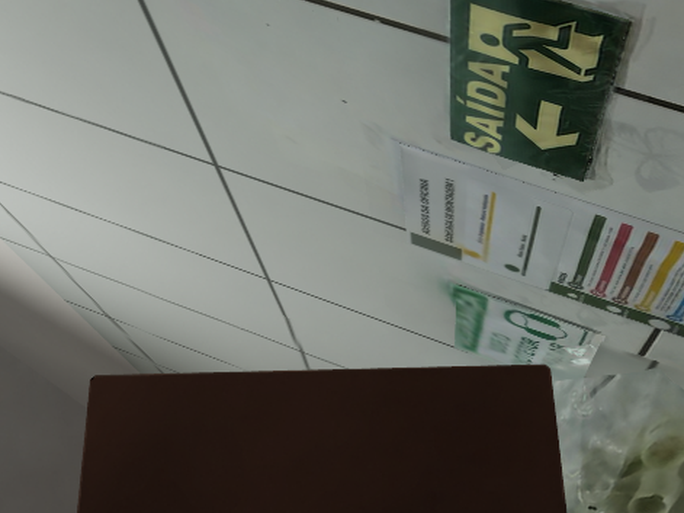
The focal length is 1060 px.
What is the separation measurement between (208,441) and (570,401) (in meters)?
0.948

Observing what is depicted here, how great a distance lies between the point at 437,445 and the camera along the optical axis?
0.417 feet

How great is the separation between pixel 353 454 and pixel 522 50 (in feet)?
1.831

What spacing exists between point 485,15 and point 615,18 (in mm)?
79

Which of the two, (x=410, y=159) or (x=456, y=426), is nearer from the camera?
(x=456, y=426)

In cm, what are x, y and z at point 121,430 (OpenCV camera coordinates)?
(-2.7, 2.1, 12.9)

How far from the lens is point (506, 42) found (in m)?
0.652

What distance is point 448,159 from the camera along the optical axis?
0.839 metres

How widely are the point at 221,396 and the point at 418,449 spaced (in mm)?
25

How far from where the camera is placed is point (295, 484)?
126 millimetres

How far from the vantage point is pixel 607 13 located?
1.938 feet

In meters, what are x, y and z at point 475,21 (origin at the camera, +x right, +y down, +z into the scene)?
(0.081, -0.142, 0.643)

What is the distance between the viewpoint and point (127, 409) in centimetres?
13.0

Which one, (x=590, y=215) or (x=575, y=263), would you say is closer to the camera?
(x=590, y=215)

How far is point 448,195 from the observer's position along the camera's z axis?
0.904m

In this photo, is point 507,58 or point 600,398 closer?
point 507,58

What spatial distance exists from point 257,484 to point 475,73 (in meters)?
0.601

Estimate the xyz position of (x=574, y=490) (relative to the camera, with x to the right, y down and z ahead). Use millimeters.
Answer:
(213, 214, 990)

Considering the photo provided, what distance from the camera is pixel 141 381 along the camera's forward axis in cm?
13.2

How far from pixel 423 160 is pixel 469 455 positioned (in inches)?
29.20

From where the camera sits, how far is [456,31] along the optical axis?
662 millimetres

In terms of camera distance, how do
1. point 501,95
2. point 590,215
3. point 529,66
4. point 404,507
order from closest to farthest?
point 404,507 → point 529,66 → point 501,95 → point 590,215

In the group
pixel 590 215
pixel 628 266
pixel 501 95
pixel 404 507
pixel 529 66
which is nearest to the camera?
pixel 404 507
